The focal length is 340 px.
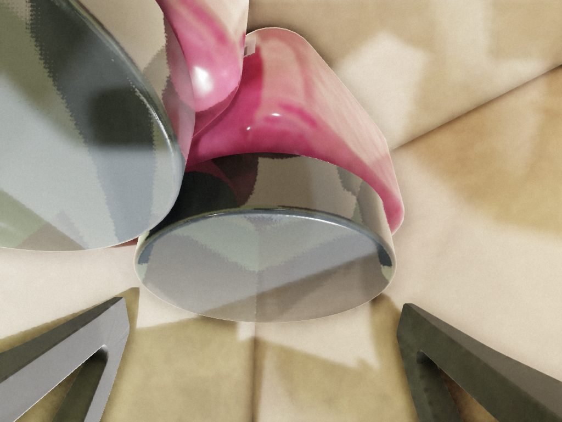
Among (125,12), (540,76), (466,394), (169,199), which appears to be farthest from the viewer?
(540,76)

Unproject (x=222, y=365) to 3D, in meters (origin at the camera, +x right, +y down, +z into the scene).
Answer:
(-0.025, 0.066, 0.145)

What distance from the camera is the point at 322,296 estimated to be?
0.12 metres

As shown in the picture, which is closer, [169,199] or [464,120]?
[169,199]

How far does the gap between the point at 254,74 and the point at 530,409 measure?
96 millimetres

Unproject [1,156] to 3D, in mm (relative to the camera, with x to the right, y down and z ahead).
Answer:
(-53, -10, 65)

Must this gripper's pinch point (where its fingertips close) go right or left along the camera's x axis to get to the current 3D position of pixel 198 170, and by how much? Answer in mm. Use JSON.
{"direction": "left", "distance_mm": 17}

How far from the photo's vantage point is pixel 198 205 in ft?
0.28

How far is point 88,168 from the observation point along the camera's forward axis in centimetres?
6.8

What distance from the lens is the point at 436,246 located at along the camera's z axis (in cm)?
12.6

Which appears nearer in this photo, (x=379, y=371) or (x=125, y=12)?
(x=125, y=12)

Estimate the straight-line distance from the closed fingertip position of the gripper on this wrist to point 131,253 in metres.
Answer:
0.06

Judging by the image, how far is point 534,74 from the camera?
0.421 feet

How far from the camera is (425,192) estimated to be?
13.9cm

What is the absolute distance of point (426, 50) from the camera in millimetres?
120

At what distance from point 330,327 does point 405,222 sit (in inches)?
2.09

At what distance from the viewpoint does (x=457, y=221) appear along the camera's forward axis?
0.409ft

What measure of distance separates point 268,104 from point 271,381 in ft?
0.39

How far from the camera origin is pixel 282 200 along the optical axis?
82 millimetres

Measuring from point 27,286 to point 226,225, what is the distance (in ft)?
0.22

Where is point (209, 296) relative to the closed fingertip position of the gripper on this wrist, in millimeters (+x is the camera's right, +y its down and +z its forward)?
(-21, -3, 10)

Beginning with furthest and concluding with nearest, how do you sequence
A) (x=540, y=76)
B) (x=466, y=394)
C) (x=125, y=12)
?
(x=540, y=76) > (x=466, y=394) > (x=125, y=12)

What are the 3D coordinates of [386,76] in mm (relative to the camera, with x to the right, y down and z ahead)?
(40, -51, 129)

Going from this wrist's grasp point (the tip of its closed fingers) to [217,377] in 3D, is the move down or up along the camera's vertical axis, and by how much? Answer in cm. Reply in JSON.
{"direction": "down", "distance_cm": 3.5}

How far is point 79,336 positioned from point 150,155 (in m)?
0.05

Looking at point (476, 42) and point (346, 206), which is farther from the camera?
point (476, 42)
